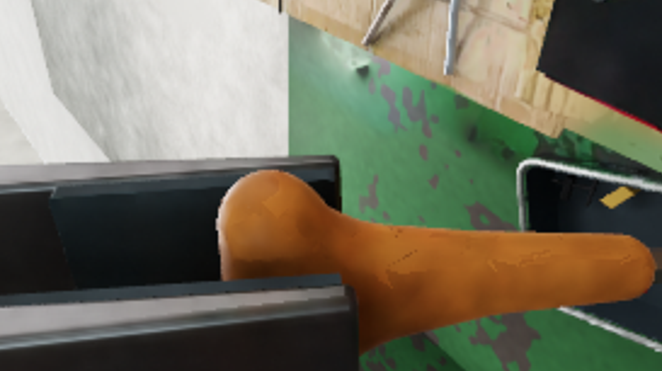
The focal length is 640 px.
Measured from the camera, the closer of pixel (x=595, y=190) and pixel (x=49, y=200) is pixel (x=49, y=200).
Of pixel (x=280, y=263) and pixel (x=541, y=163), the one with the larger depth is pixel (x=541, y=163).
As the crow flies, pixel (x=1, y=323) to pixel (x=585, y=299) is 3 inches.
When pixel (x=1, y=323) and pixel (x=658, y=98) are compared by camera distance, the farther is pixel (x=658, y=98).
